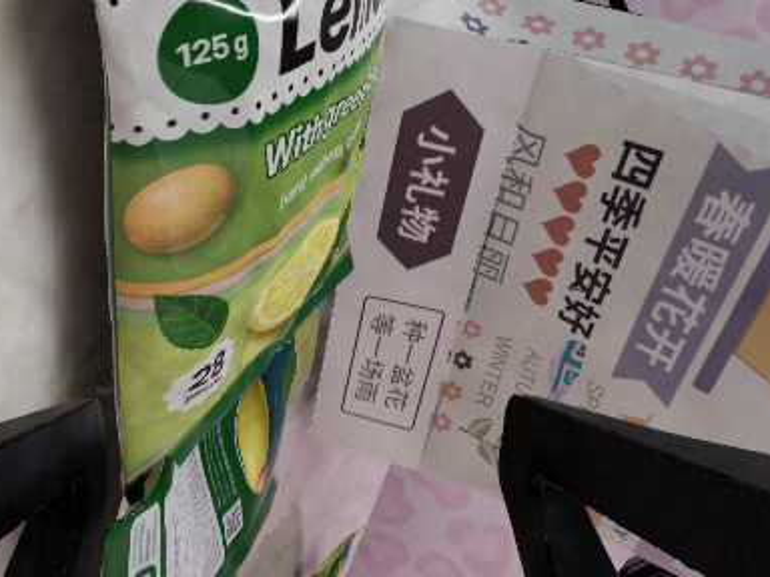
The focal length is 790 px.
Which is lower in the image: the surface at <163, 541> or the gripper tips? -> the surface at <163, 541>
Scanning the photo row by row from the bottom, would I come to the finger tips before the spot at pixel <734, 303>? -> yes
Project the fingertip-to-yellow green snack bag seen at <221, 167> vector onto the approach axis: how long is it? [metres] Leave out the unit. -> 0.051
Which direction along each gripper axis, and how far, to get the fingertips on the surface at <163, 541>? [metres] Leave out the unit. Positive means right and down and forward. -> (-0.034, 0.069, 0.065)
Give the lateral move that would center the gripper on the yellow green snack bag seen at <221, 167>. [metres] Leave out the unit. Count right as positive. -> -0.015
